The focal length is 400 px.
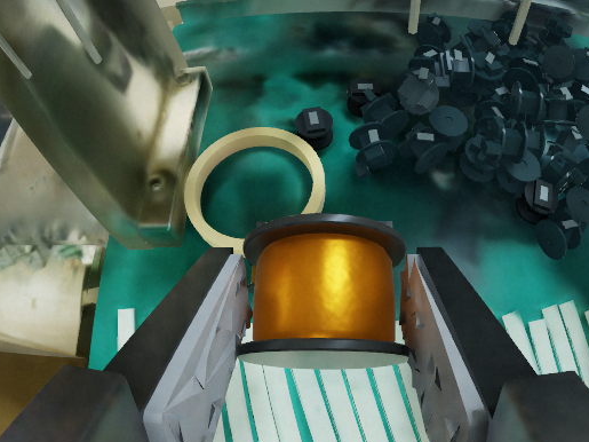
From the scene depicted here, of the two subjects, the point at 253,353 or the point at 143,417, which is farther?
the point at 253,353

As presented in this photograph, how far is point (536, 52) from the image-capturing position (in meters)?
0.311

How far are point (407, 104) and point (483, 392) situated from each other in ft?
0.930

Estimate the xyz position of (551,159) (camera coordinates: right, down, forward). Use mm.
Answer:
(190, -48, 255)

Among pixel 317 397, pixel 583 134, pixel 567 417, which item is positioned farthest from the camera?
pixel 583 134

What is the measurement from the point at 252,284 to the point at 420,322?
19.6cm

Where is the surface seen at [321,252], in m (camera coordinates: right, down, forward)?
(0.004, 0.005, 0.058)

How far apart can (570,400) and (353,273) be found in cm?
3.6

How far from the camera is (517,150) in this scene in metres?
0.251

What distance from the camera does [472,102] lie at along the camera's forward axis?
1.026 ft

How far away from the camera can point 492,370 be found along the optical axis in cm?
3.5

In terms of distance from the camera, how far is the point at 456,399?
0.034 m

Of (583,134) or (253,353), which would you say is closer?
(253,353)

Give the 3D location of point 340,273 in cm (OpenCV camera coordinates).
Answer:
(0.6, 0.7, 5.6)

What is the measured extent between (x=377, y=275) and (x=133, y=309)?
0.806ft

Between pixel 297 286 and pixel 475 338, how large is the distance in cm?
2.5

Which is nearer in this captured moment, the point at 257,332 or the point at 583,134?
the point at 257,332

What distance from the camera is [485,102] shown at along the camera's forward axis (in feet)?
0.938

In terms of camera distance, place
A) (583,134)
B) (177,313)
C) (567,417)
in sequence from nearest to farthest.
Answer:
1. (567,417)
2. (177,313)
3. (583,134)

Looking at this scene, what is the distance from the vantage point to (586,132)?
25.4 centimetres

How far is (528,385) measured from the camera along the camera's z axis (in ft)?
0.086

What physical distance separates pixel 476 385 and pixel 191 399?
0.029 m

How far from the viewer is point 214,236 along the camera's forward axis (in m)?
0.270
